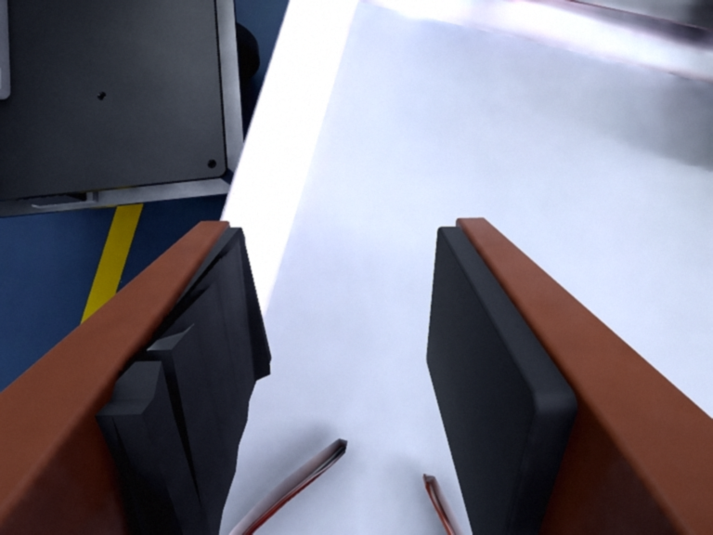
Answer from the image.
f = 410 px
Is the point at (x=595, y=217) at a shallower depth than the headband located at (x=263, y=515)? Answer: No
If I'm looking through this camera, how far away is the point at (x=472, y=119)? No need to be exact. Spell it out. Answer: Twenty centimetres
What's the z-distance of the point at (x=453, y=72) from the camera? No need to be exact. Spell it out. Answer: Twenty centimetres
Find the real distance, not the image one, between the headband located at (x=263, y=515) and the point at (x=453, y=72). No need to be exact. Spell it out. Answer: Twenty-two centimetres
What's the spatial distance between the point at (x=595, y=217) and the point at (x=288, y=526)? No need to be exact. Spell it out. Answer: Twenty-one centimetres
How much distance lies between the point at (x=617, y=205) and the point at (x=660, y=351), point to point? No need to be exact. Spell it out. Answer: Seven centimetres
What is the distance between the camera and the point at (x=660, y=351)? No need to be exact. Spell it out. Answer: Nineteen centimetres
